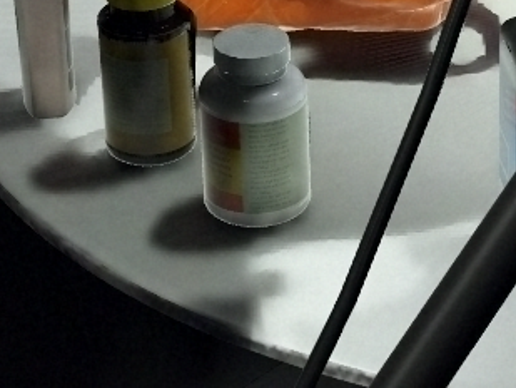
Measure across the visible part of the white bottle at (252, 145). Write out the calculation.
Actual span ≈ 5.5 cm
Edge pixels: (202, 147), (308, 143)
Span in the image = sqrt((308 - 202)^2 + (147 - 143)^2) = 106 px
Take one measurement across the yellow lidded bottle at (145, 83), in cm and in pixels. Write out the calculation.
Actual span ≈ 5.0 cm
Edge pixels: (102, 86), (195, 81)
Span in the image = sqrt((195 - 102)^2 + (86 - 81)^2) = 93 px
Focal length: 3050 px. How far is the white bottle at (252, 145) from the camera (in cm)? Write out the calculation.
Distance from the camera = focal length * actual span / span in the image = 3050 * 5.5 / 106 = 158.3 cm
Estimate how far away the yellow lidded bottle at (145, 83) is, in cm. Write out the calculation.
Distance from the camera = focal length * actual span / span in the image = 3050 * 5.0 / 93 = 164.0 cm
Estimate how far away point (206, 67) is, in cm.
173.4
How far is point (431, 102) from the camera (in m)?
0.97
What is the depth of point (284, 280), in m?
1.53
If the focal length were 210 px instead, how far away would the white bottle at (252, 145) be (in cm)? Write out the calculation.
Distance from the camera = focal length * actual span / span in the image = 210 * 5.5 / 106 = 10.9 cm
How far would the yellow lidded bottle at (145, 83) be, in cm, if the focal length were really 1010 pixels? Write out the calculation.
Distance from the camera = focal length * actual span / span in the image = 1010 * 5.0 / 93 = 54.3 cm
